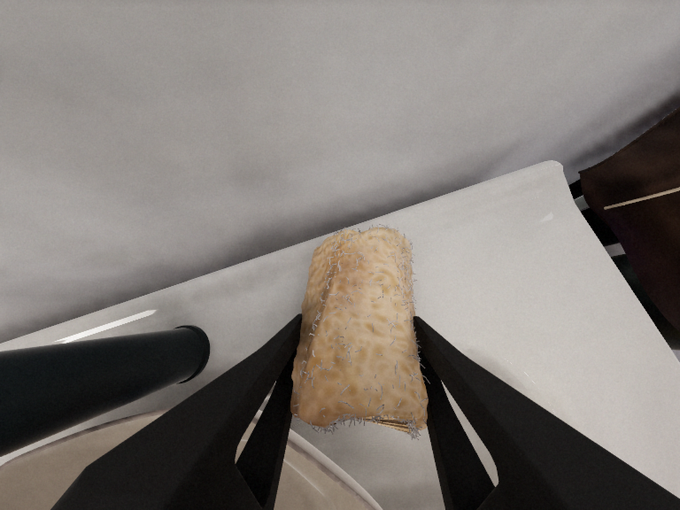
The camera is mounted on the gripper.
How far off is the point at <271, 163> from whoever took this picture, in cm? A rough figure will do. Answer in JSON.
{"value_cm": 13}
Tell me the distance from the camera to the point at <380, 457>. In cm, please. A rough figure will do. Answer in JSON.
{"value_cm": 25}
how far between the point at <209, 97> and the point at <354, 152>
In cm, please. A rough figure will do. Answer in JSON.
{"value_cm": 9}
I want to know how far the point at <29, 473> is from the camera. In cm, please. A rough figure will do. Answer in JSON.
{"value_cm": 13}
the depth at the point at <354, 152>, in cm? A rough figure will do. Answer in JSON.
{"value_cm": 15}
How far is the point at <209, 97> from me, looking through this camera, in cm? A rough figure will do. Answer in JSON.
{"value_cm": 9}
